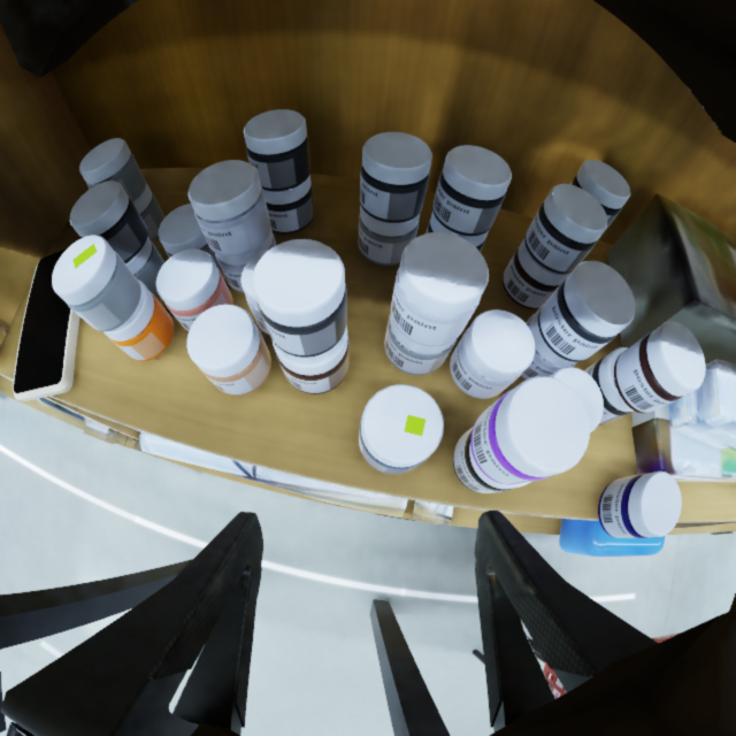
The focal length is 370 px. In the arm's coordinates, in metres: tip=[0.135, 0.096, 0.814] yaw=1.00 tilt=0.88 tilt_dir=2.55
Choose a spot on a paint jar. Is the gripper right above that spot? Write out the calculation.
Paint jar: pixel (300, 343)
Spot straight below the gripper: (353, 510)
Gap right in the image ≈ -0.034 m
Gap up in the image ≈ 0.090 m
Image right, in the arm's axes = (cos(yaw), sin(yaw)) = (cos(1.00), sin(1.00)) = (0.540, 0.841)
Image up, in the arm's axes = (-sin(yaw), cos(yaw)) = (-0.841, 0.540)
Move = gap right × image right + gap up × image up = -0.034 × (0.540, 0.841) + 0.090 × (-0.841, 0.540) = (-0.094, 0.020) m
New position = tip + move = (0.135, 0.096) + (-0.094, 0.020) = (0.041, 0.116) m
Distance to move = √((-0.094)² + 0.020²) = 0.096 m
Lined up (within 0.02 m)? 0.096 ≥ 0.02, so no
